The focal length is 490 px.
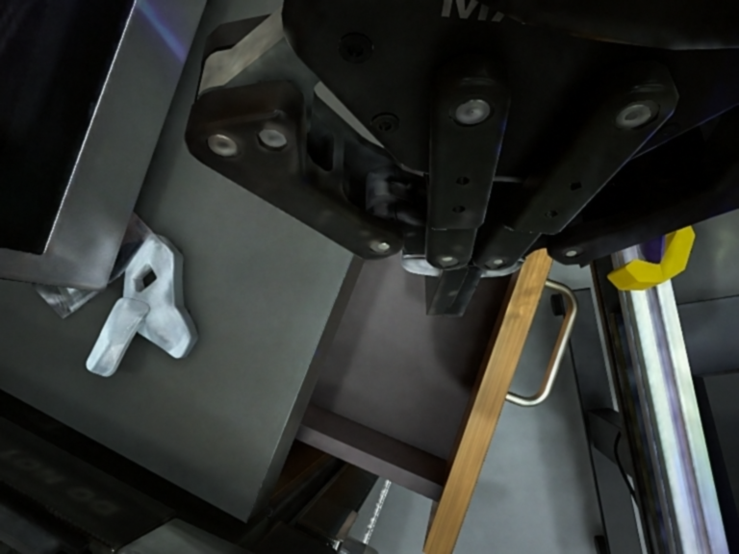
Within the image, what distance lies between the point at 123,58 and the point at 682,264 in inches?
14.28

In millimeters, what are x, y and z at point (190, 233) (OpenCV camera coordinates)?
(-131, -32, 357)

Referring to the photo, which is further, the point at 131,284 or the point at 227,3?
the point at 227,3

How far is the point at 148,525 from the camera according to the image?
28.2 centimetres

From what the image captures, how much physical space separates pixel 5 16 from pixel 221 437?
262 mm

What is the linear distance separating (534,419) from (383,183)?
1.097 m

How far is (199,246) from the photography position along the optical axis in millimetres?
354

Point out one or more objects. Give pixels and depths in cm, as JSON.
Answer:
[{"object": "white plastic clip", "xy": [153, 322], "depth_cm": 33.6}]

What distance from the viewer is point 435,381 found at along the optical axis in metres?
0.448

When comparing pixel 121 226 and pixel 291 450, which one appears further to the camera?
pixel 291 450

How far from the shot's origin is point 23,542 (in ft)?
0.829

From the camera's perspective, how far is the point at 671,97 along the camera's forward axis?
0.235 ft

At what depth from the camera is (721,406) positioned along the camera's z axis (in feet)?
0.982

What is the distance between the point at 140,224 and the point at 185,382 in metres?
0.121

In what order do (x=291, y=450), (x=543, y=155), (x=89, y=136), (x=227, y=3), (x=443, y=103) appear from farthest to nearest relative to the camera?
(x=291, y=450) → (x=227, y=3) → (x=89, y=136) → (x=543, y=155) → (x=443, y=103)

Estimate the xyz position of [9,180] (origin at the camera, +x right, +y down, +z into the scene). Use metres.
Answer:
(-0.184, -0.049, 0.250)

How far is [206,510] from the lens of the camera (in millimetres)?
332

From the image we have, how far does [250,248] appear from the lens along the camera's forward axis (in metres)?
0.347
